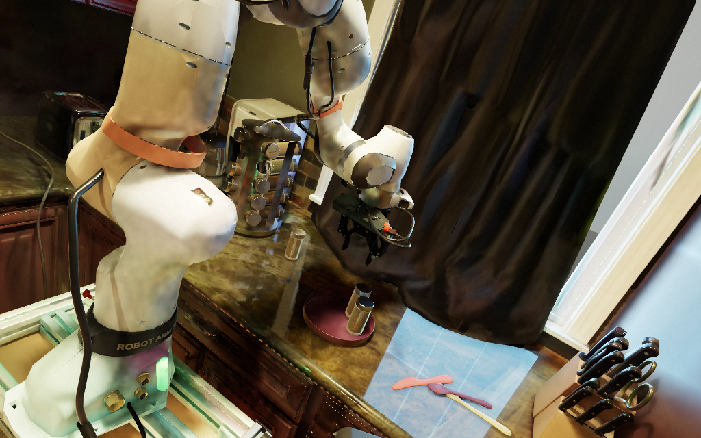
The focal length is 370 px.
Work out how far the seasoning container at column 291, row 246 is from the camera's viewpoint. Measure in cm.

About 113.1 cm.

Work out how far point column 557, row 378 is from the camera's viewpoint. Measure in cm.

About 84.8 cm.

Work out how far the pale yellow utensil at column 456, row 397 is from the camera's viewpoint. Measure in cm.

About 84.9 cm.

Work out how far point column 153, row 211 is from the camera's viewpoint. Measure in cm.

About 43.4 cm.

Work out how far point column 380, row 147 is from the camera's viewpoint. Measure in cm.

About 76.3 cm.

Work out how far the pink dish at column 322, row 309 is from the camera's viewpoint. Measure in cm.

About 98.0 cm.

